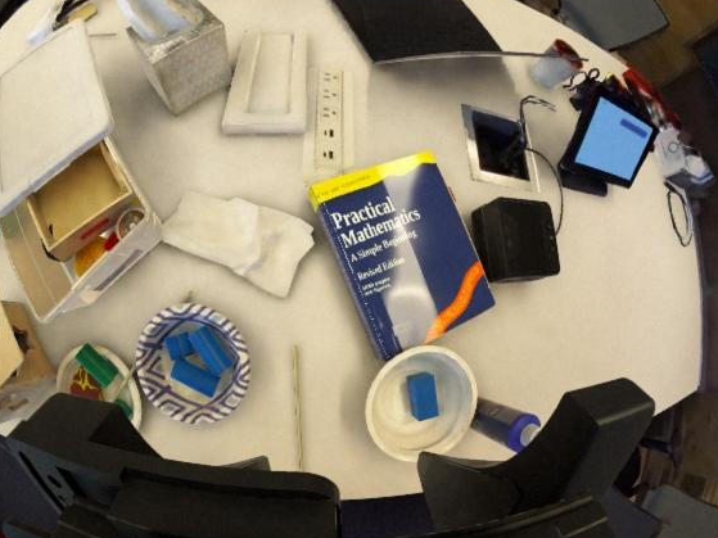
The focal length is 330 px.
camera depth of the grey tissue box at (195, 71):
368 mm
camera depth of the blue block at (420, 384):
410 mm
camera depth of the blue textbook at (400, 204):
427 mm
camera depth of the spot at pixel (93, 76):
285 mm
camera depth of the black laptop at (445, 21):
564 mm
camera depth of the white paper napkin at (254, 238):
398 mm
